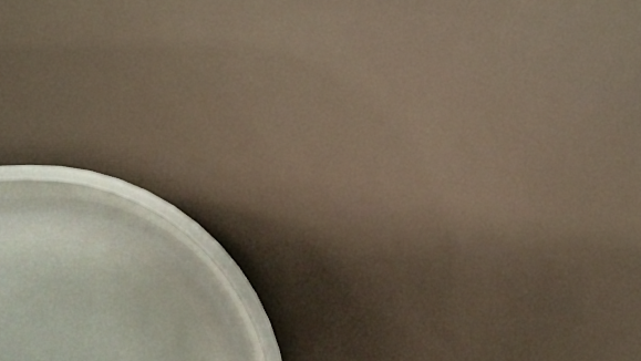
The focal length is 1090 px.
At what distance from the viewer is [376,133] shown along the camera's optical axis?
16.2cm

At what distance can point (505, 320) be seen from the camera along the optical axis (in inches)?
6.35

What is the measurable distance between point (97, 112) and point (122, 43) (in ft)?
0.04

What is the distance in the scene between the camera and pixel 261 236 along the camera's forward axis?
0.16 metres

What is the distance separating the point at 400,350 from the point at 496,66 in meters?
0.04

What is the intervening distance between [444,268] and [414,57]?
0.104ft

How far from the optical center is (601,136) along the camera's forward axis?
0.16 metres

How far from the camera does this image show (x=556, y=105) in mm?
159

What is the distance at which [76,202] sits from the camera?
6.30 inches

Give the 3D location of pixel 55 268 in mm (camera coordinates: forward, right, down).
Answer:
(164, -39, 13)

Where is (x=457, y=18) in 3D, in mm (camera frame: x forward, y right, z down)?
(160, 20, -24)

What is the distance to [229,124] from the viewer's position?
163mm

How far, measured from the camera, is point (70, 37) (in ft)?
0.54

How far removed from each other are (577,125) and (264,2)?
50 mm

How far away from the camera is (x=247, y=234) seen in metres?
0.16

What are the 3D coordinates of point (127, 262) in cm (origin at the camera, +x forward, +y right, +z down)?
(16.3, -2.8, 1.2)

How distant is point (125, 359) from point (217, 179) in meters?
0.03

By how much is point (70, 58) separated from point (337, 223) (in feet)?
0.15
